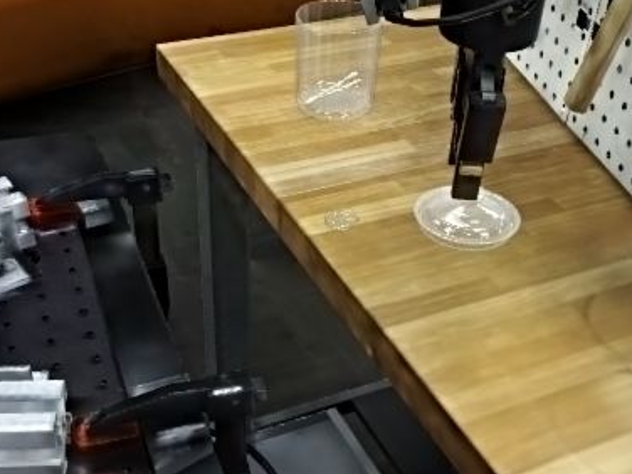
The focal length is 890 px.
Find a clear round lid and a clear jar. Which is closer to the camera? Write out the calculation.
Clear round lid: at (434, 209), depth: about 77.4 cm
Clear jar: at (338, 37), depth: about 85.9 cm
Depths: 77.4 < 85.9
Answer: clear round lid
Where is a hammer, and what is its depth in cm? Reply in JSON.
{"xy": [575, 94], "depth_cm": 76.7}
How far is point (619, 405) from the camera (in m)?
0.62
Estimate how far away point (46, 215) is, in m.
0.67
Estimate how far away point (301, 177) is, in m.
0.84
